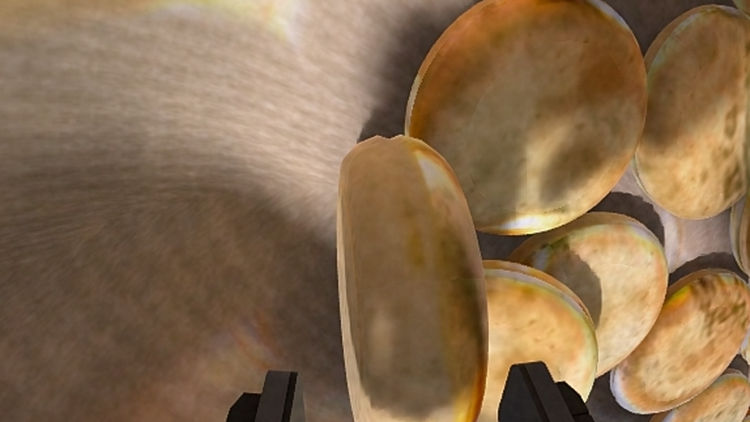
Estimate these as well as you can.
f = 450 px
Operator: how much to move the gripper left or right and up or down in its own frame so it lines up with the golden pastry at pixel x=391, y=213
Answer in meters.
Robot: 0.004 meters to the left / 0.041 meters up
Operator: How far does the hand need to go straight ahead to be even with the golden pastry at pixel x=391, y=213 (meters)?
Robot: 0.016 meters
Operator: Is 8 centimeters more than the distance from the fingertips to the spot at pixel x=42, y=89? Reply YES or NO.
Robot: NO
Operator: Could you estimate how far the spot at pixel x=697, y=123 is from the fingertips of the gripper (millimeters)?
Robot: 153 millimeters
